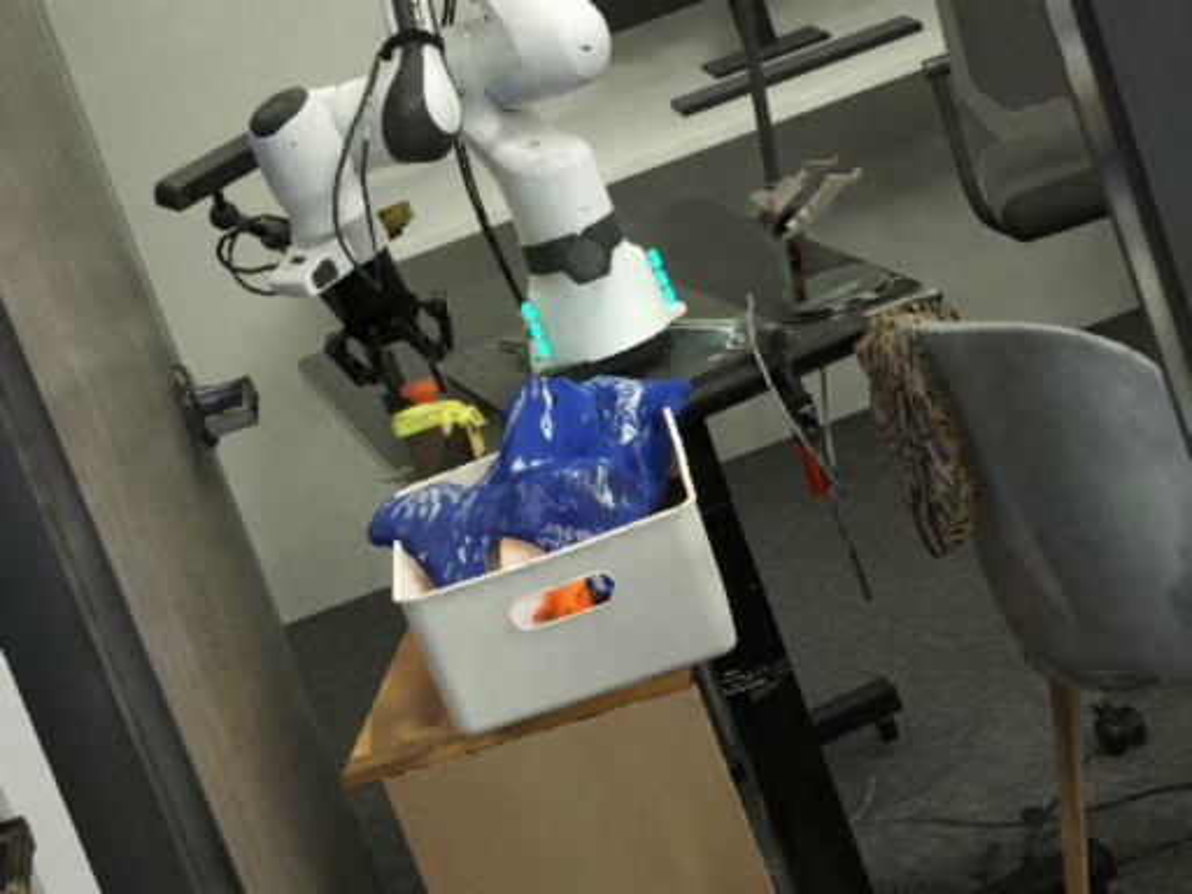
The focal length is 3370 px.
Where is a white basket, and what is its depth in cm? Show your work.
Location: (676, 569)
Opposite edges: (410, 626), (703, 528)
Size in the image = √((703 − 410)² + (626 − 528)²) = 309 px
Actual size ≈ 28.2 cm
Depth = focal length × actual size ÷ size in the image = 3370 × 28.2 ÷ 309 = 307.6 cm
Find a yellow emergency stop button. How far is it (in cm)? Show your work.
Location: (436, 450)
Opposite edges: (393, 427), (483, 444)
Size in the image = √((483 − 393)² + (444 − 427)²) = 92 px
Actual size ≈ 9.8 cm
Depth = focal length × actual size ÷ size in the image = 3370 × 9.8 ÷ 92 = 359.0 cm
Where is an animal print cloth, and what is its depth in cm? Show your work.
Location: (941, 487)
Opposite edges: (906, 305), (929, 554)
Size in the image = √((929 − 906)² + (554 − 305)²) = 250 px
Actual size ≈ 25.3 cm
Depth = focal length × actual size ÷ size in the image = 3370 × 25.3 ÷ 250 = 341.0 cm
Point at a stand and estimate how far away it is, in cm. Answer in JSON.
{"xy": [811, 301], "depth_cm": 379.1}
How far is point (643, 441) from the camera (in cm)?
336.8
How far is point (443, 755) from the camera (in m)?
3.128
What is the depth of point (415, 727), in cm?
319.9
